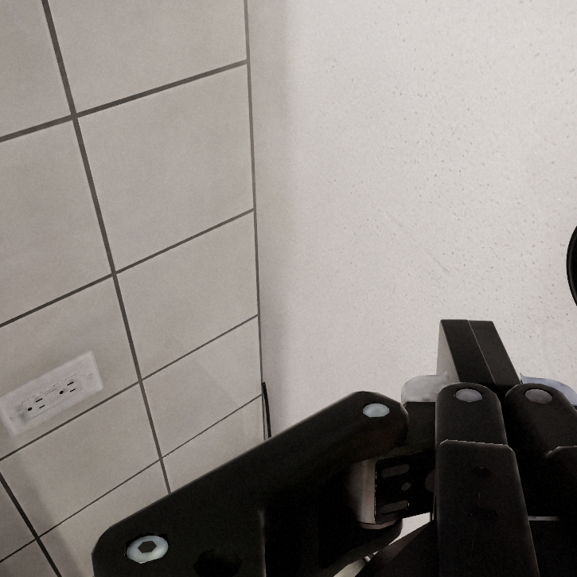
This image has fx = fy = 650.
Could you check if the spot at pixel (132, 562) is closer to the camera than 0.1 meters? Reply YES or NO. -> YES
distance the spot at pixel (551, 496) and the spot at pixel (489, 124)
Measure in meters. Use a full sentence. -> From the spot at pixel (551, 496) to the spot at pixel (489, 124) it is 0.439 meters.
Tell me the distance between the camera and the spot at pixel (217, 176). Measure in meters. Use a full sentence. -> From the lens, the spot at pixel (217, 176) is about 0.784 meters away.
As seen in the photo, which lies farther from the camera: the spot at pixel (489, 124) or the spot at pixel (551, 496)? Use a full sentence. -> Between the spot at pixel (489, 124) and the spot at pixel (551, 496), the one lying at greater depth is the spot at pixel (489, 124).
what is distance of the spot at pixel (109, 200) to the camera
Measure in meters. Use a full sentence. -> From the viewpoint of this photo, the spot at pixel (109, 200) is 0.707 meters away.
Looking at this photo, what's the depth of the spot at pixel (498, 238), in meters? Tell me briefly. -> The spot at pixel (498, 238) sits 0.537 meters from the camera.
